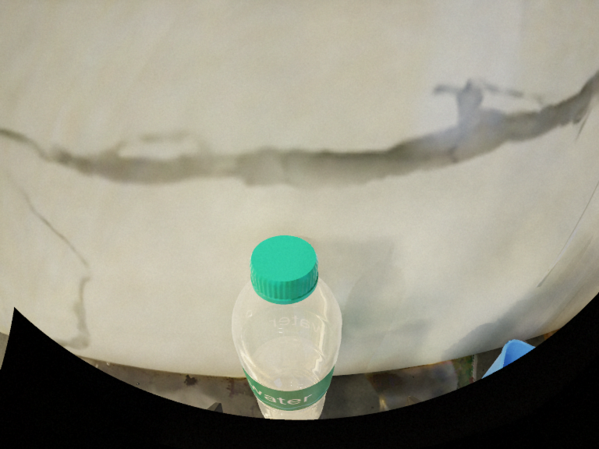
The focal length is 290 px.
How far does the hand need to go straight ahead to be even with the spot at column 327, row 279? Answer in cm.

6.1

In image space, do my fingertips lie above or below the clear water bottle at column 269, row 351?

below

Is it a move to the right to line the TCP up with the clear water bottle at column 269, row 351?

nope

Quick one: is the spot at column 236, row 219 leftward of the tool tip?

yep

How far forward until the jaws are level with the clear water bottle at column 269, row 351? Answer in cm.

0.5

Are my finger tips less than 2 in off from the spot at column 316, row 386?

yep

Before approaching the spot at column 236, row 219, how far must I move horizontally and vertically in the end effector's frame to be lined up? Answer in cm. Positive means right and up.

[-3.8, 8.7]

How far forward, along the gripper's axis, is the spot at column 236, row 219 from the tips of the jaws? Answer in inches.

1.5

